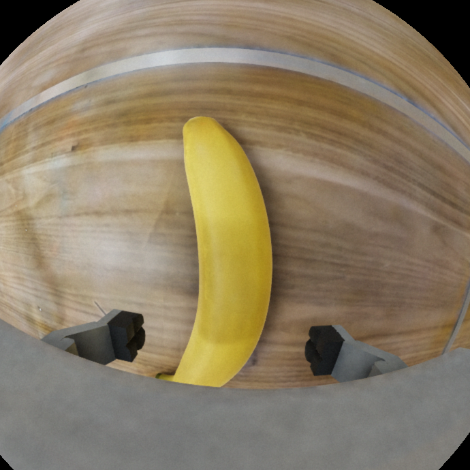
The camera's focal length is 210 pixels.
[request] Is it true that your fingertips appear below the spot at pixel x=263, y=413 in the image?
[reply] No
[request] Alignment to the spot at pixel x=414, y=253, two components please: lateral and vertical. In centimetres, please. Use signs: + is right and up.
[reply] 14.7, 3.5
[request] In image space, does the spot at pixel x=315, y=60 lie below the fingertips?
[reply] No
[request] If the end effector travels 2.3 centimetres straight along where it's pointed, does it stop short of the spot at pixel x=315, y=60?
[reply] Yes
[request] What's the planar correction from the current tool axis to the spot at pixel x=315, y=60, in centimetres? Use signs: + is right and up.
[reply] 6.3, 17.5
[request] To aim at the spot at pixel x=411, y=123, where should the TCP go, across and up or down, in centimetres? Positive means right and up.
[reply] 15.0, 14.3
